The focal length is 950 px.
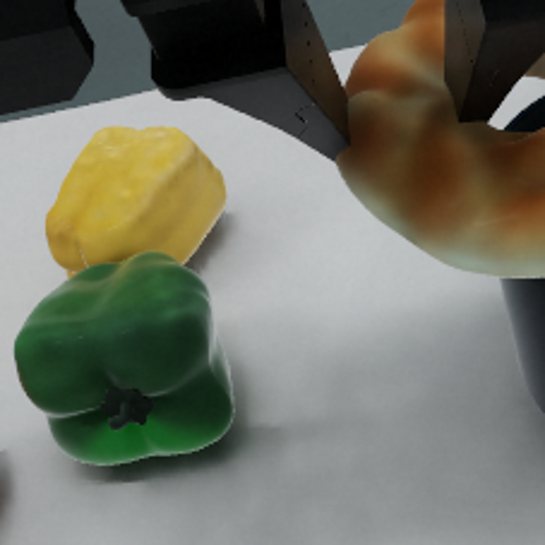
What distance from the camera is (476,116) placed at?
23.3 cm

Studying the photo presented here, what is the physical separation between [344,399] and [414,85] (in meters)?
0.166

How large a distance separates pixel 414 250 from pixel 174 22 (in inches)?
10.70

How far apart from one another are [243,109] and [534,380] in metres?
0.170

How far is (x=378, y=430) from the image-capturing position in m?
0.359

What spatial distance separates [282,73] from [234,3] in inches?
0.65

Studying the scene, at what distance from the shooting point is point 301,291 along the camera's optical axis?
17.44 inches

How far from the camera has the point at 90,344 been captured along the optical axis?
1.099ft

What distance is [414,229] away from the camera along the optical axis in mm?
231

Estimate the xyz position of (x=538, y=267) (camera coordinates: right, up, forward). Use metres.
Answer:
(0.063, 0.001, 0.218)

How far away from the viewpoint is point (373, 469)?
344mm

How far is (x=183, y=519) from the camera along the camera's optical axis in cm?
34.8

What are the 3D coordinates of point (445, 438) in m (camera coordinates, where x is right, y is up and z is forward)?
(0.064, -0.061, 0.347)

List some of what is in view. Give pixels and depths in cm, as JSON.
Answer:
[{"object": "green bell pepper", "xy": [121, 358], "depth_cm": 33.2}]

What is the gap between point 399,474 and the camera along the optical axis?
0.339 metres

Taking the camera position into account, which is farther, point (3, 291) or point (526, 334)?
point (3, 291)
